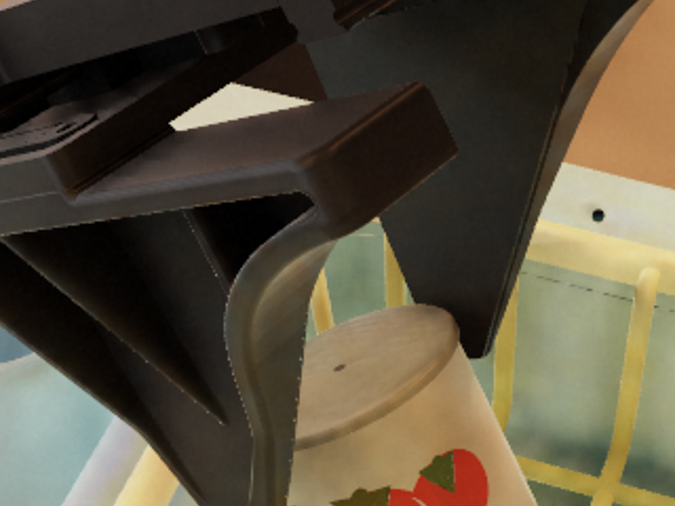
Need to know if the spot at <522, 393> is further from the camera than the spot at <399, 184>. Yes
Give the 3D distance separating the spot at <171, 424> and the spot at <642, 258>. 11.0 centimetres
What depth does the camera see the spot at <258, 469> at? 27.1 centimetres
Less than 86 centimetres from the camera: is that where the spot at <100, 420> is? Yes
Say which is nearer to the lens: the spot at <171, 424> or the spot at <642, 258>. The spot at <171, 424>
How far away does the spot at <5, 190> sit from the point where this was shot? 23.8 centimetres
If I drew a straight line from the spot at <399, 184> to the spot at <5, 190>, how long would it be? 6.7 centimetres
